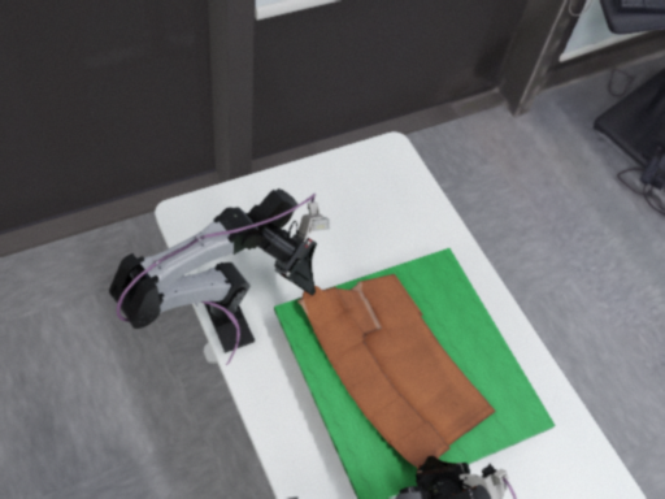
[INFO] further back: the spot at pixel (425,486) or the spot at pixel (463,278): The spot at pixel (463,278)
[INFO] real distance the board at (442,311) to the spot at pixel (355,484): 0.45 metres
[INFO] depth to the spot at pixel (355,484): 1.55 metres
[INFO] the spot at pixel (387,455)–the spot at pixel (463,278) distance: 0.47 metres
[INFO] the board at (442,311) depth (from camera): 1.78 metres
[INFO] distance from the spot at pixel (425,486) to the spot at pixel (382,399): 0.24 metres
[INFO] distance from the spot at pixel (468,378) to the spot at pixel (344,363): 0.27 metres
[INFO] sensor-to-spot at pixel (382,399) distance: 1.64 metres
